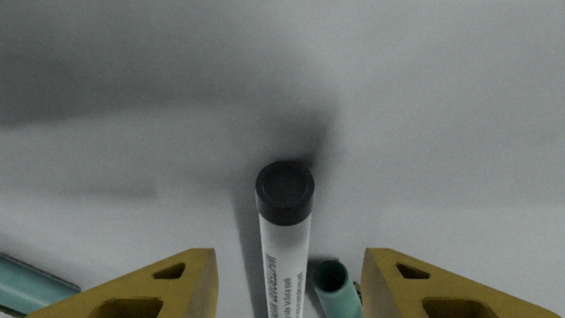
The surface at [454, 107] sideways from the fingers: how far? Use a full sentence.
Measured sideways from the fingers, the position of the surface at [454, 107] is 32 millimetres right.
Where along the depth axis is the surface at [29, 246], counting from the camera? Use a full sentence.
Relative to the camera, the surface at [29, 246] sits at a depth of 131 millimetres.
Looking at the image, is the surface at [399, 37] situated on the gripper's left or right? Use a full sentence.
The surface at [399, 37] is positioned to the gripper's right.
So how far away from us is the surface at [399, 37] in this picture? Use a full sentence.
From the lens, the surface at [399, 37] is about 76 millimetres away.
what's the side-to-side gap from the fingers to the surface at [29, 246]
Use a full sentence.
Laterally, the surface at [29, 246] lies away from the gripper tips by 75 millimetres left.
